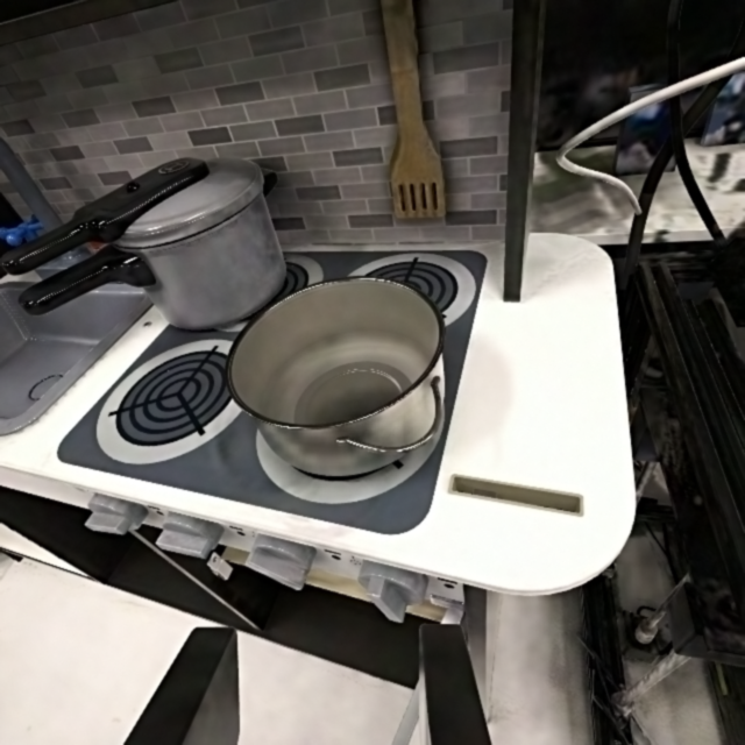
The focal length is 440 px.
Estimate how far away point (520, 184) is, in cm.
25.8
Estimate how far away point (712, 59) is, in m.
0.489
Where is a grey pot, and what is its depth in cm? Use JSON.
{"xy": [232, 274], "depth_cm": 33.4}
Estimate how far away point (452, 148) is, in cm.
33.6
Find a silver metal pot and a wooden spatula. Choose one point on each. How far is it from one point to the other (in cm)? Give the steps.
Silver metal pot: at (339, 402), depth ≈ 27.7 cm
Wooden spatula: at (398, 22), depth ≈ 28.1 cm
Gap in the image plane ≈ 24.7 cm
Depth gap = 28.1 - 27.7 = 0.4 cm
Total distance = √(gap in the image plane² + depth gap²) = √(24.7² + 0.4²) = 24.7 cm
